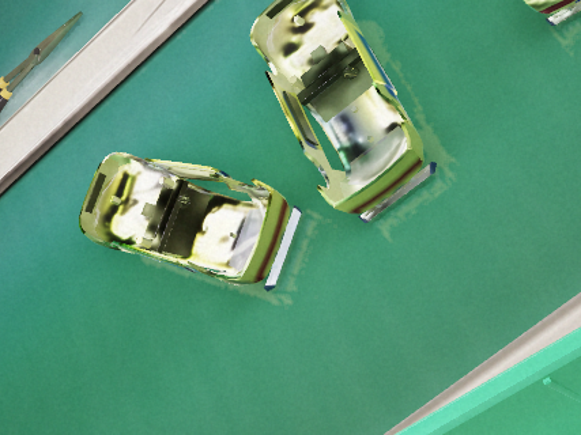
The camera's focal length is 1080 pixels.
Query: What's the front-to-back distance from pixel (565, 362) to pixel (289, 220), relative to the camera? Answer in cm. Answer in a sentence.
Result: I'd say 18.2 cm.
Query: What distance separates pixel (289, 220) from pixel (264, 12)? Answer in cm. Tell me briefly.
Result: Straight line: 11.2 cm.
Query: how far is pixel (561, 3) from pixel (144, 222) in real life
Answer in cm. Answer in a sentence.
Result: I get 25.0 cm.
Query: Of the two, pixel (287, 83) and pixel (561, 3), which one is farther back? Answer in a sentence.
Result: Pixel (287, 83) is deeper.
Query: What's the distance from my viewpoint to pixel (264, 12)? Answer in cm. Answer in a sentence.
Result: Its depth is about 56.1 cm.
Query: Need depth of pixel (340, 53) from the camera. Answer in cm. Answer in a sentence.
Result: Pixel (340, 53) sits about 53.9 cm away.
Query: Checking: how far is pixel (144, 222) from my camera right now? Answer in cm. Answer in a sentence.
Result: It's about 58.9 cm away.
